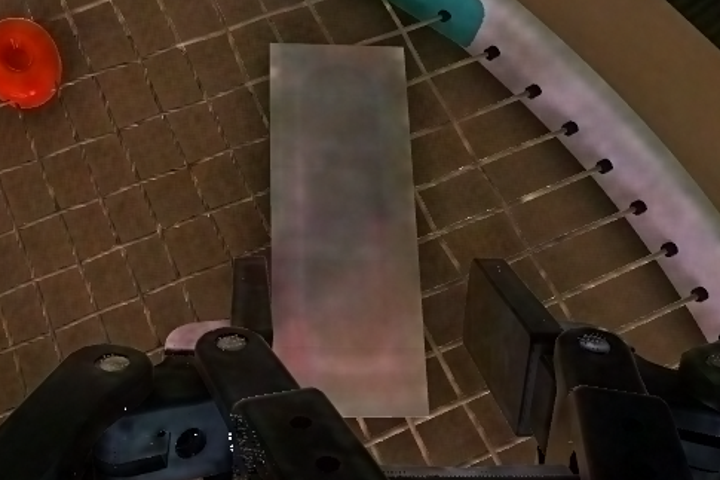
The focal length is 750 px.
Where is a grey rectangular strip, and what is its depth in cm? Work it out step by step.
Position in the image: (331, 153)
Edges: (328, 44), (353, 417)
Span in the image = sqrt((353 - 328)^2 + (417 - 44)^2) = 374 px
Physical span: about 9.4 cm
Distance = focal length * physical span / span in the image = 750 * 9.4 / 374 = 18.9 cm
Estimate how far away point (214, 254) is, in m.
0.191
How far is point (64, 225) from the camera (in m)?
0.178
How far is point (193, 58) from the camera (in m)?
0.211
